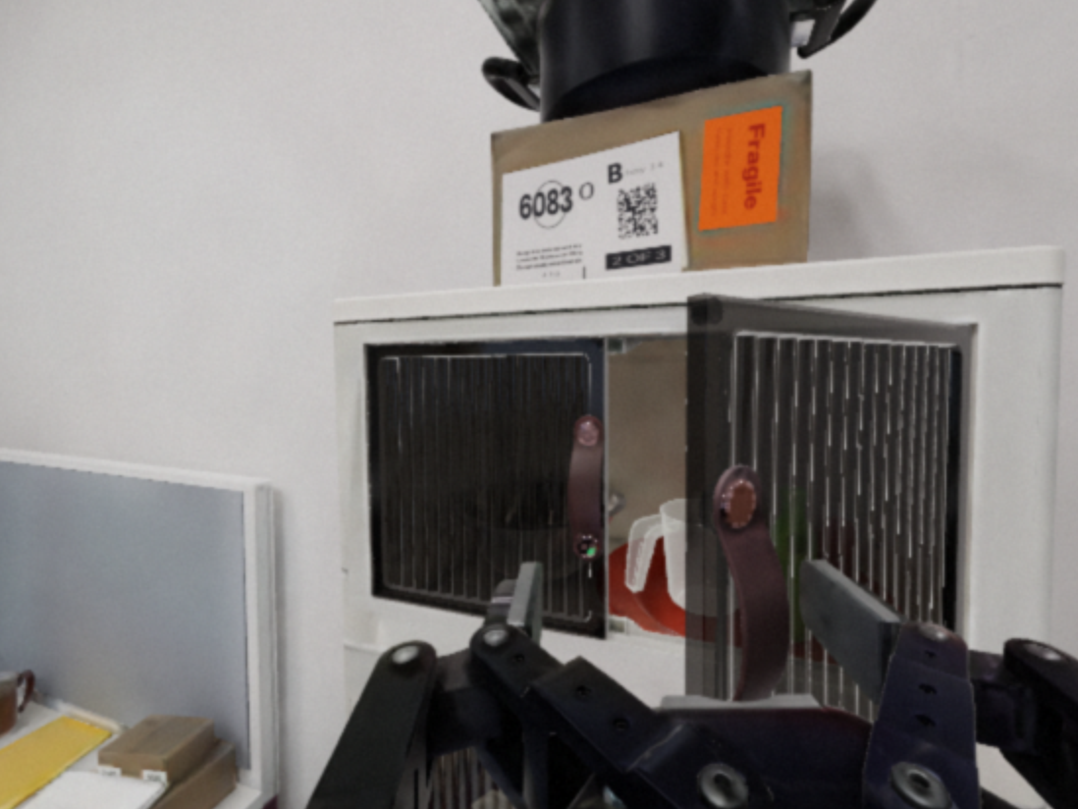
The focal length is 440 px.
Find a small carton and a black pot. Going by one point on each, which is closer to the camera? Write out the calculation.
Small carton: at (171, 760), depth: about 70.9 cm
Black pot: at (711, 24), depth: about 31.7 cm
Comparison: 31.7 < 70.9
Closer: black pot
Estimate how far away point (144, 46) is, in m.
0.906
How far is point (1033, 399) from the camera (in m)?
0.217
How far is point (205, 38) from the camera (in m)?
0.851
